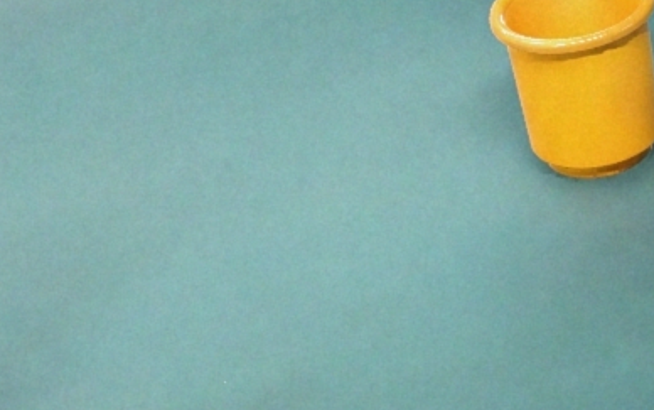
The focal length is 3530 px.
measured depth of the orange cup seen at (575, 7) (m): 1.30
depth separation pixel (312, 316) to pixel (39, 9) (m): 0.24
distance from camera to pixel (535, 302) (m): 1.23
